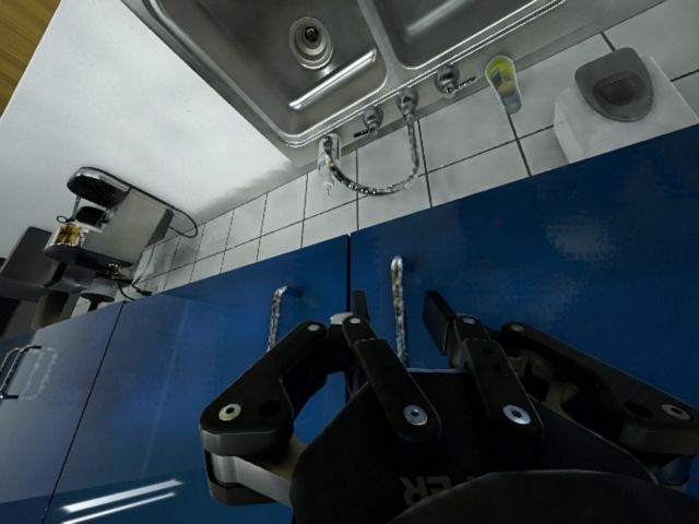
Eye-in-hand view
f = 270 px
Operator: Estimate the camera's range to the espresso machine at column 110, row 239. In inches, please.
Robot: around 36.8 inches
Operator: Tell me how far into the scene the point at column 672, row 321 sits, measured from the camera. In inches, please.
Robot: around 4.9 inches
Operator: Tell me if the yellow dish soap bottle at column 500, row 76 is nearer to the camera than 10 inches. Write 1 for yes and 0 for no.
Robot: 0
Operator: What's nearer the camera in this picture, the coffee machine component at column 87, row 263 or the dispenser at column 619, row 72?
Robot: the dispenser
